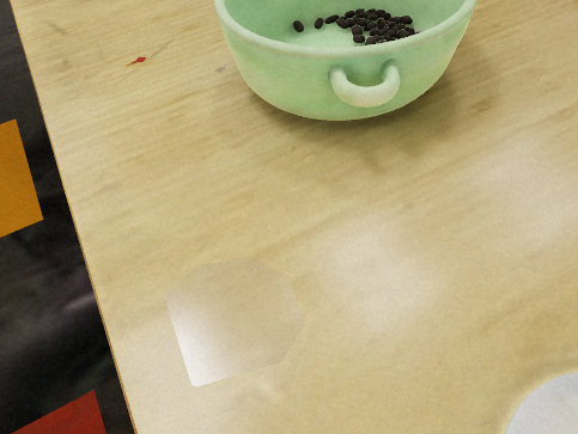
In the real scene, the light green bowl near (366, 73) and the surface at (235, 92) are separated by 10.5 cm, point to point.
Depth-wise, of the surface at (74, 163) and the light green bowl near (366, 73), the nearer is the light green bowl near (366, 73).
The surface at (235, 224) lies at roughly 22.8 cm from the camera.
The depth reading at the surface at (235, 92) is 30.2 cm.
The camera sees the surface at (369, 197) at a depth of 23.3 cm.
